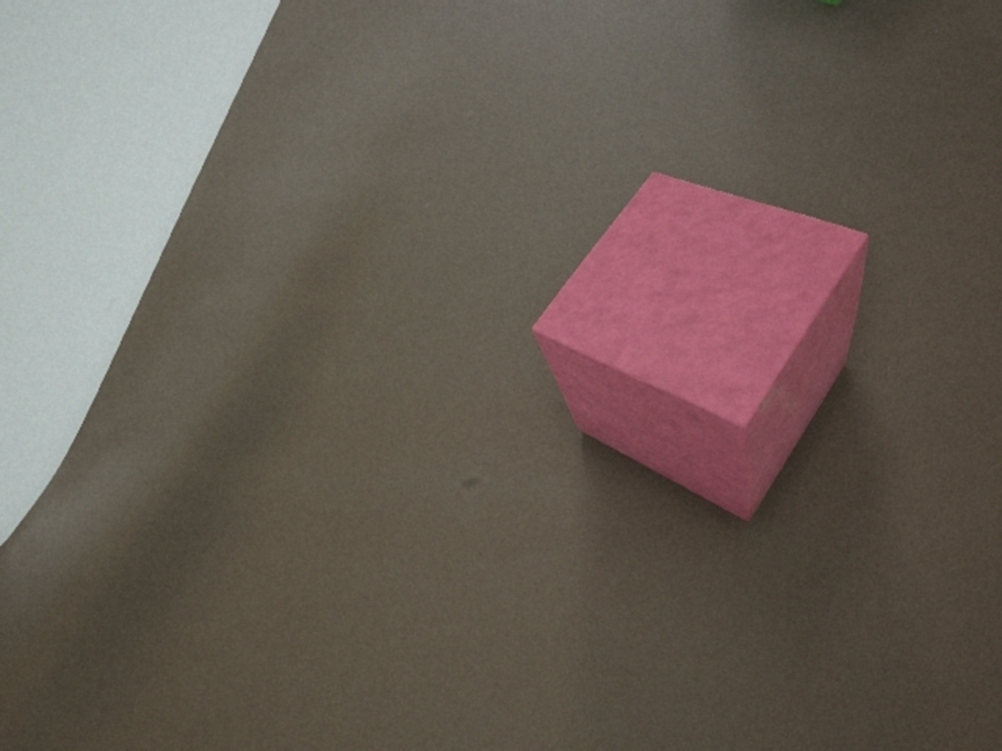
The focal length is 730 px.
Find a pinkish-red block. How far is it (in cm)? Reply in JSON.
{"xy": [736, 368], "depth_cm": 17.1}
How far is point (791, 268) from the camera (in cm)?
18.1
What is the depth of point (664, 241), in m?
0.196
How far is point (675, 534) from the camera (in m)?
0.219
